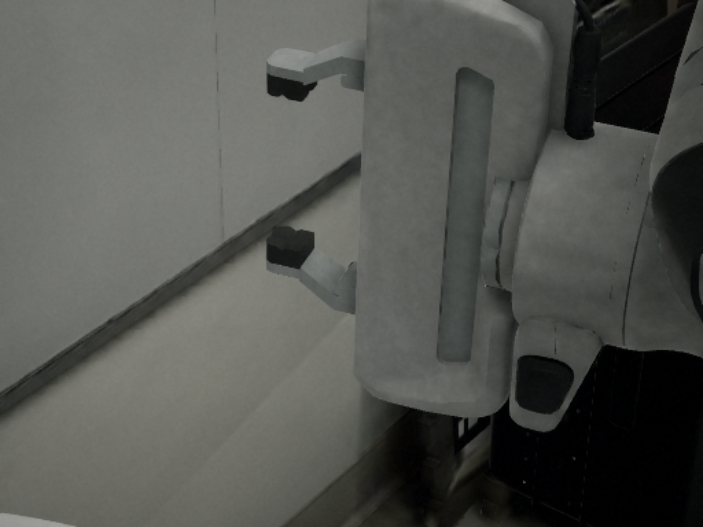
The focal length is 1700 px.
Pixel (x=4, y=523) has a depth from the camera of 118.5 centimeters.
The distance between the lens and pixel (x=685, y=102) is 58.6 centimeters.
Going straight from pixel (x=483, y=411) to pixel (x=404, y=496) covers 165.4 centimeters.
